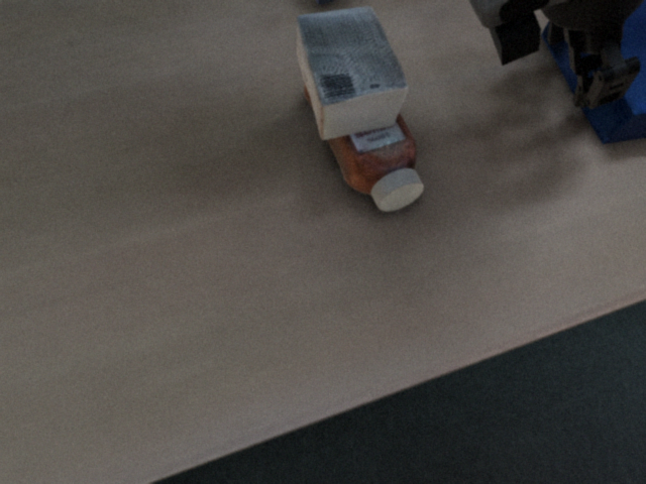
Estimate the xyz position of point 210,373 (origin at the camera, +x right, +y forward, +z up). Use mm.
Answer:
(-83, 309, -97)

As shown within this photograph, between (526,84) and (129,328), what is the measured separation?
0.443 m

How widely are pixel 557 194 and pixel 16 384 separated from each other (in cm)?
46.6

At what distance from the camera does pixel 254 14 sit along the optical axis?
1.561 feet

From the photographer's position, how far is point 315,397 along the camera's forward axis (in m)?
0.303

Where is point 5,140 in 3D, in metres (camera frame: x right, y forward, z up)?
(-0.301, 0.396, 0.096)

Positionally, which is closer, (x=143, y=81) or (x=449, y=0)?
(x=143, y=81)

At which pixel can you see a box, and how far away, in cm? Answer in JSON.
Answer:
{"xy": [337, 54], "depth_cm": 32.3}

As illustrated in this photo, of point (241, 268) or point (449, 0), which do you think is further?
point (449, 0)

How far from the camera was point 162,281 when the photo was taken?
0.339 meters

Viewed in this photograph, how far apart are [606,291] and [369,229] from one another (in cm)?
19.8

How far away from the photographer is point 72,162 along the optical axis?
38.7 centimetres

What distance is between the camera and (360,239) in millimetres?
358

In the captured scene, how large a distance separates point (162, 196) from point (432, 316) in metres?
0.254

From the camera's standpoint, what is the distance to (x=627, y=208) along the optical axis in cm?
37.5

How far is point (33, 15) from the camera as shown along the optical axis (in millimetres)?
470

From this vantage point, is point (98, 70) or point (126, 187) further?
point (98, 70)

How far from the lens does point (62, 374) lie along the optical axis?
12.11 inches
